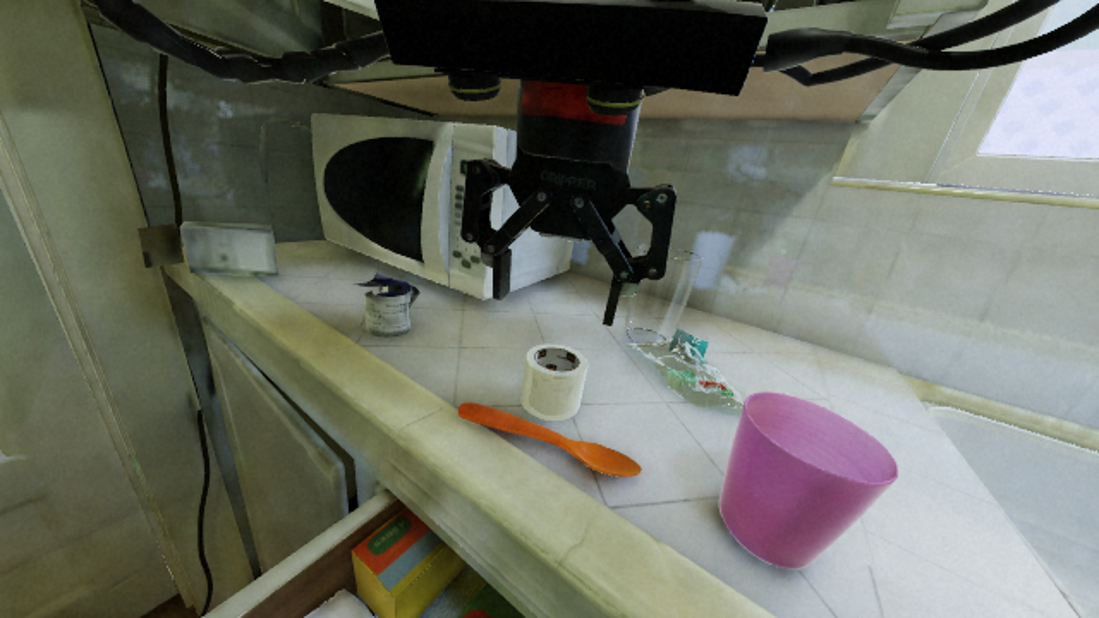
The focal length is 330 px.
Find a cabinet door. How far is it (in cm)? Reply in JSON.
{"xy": [275, 457], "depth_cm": 48.8}
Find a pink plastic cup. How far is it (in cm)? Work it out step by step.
Position in the image: (794, 445)
Opposite edges: (729, 531), (843, 417)
Size in pixels = √((843 - 729)² + (531 - 417)²) = 161 px
Actual size ≈ 10.4 cm
Depth = focal length × actual size / size in pixels = 330 × 10.4 / 161 = 21.3 cm
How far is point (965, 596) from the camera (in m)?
0.204
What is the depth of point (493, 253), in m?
0.251
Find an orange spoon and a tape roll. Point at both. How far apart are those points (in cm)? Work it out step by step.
Orange spoon: pixel (490, 416), depth ≈ 28.2 cm
Tape roll: pixel (550, 383), depth ≈ 28.6 cm
Gap across the image ≈ 5.7 cm
Depth gap = 28.6 - 28.2 = 0.4 cm
Straight-line distance = √(gap across the image² + depth gap²) = √(5.7² + 0.4²) = 5.7 cm
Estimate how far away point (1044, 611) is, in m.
0.202
